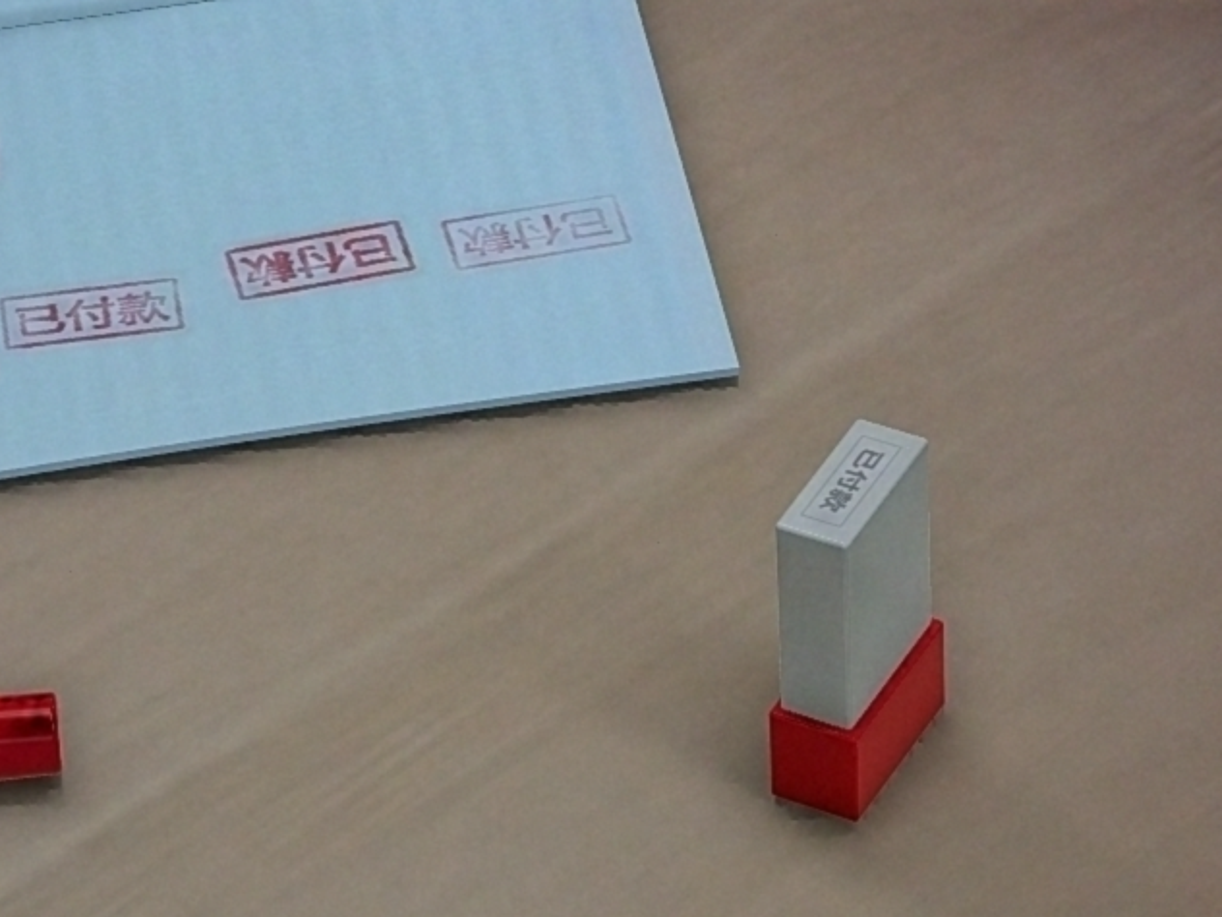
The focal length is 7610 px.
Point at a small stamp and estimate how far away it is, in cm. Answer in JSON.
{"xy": [840, 639], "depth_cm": 139.5}
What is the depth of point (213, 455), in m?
1.518
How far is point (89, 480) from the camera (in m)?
1.515
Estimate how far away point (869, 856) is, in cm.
141.5
